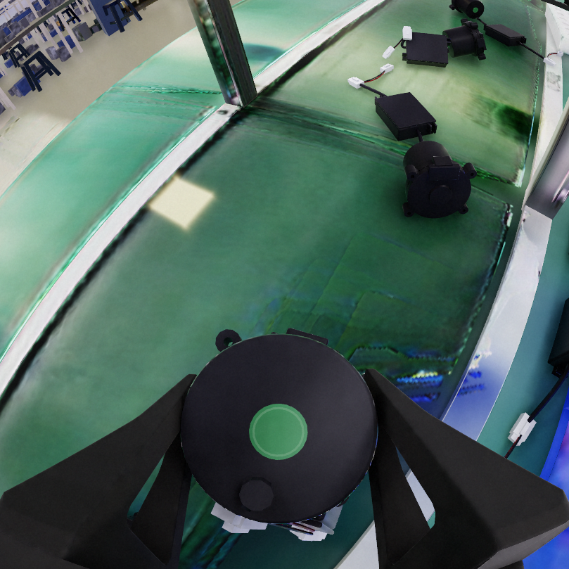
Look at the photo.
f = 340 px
the surface at x=131, y=433 distance to camera: 6.8 cm.
measured depth of the black cylindrical component at x=288, y=458: 8.3 cm.
the surface at x=317, y=486 distance from viewpoint: 8.0 cm.
deeper object, the surface at x=186, y=432 vs the surface at x=401, y=133: The surface at x=401, y=133.
distance camera to the surface at x=390, y=505: 8.1 cm.
